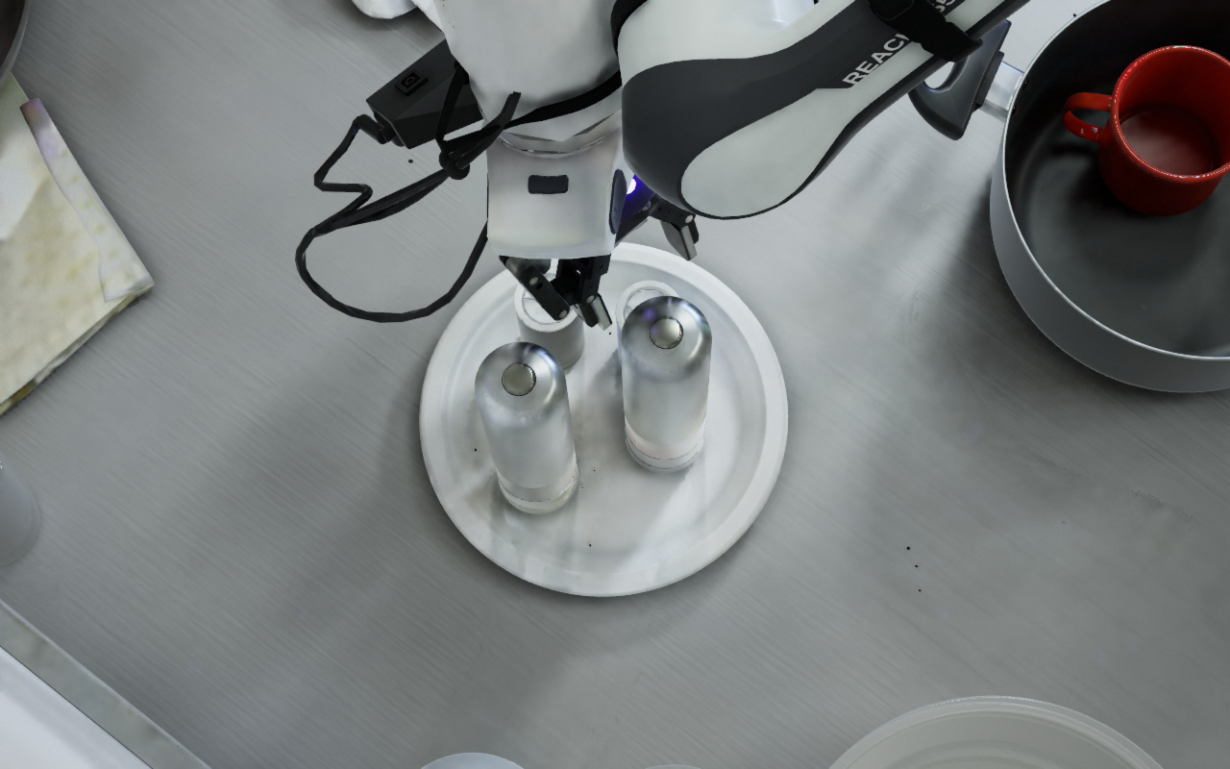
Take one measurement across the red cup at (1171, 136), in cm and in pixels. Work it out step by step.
Actual span ≈ 10.3 cm
Opposite edges: (1130, 64), (1206, 199)
Apparent span = sqrt((1206 - 1130)^2 + (199 - 64)^2) = 155 px
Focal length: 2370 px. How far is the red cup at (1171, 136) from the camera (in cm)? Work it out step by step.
Depth = focal length * actual span / apparent span = 2370 * 10.3 / 155 = 157.5 cm
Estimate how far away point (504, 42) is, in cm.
111.5
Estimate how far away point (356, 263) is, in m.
1.528
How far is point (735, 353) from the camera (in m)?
1.496
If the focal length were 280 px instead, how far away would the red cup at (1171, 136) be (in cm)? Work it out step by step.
Depth = focal length * actual span / apparent span = 280 * 10.3 / 155 = 18.6 cm
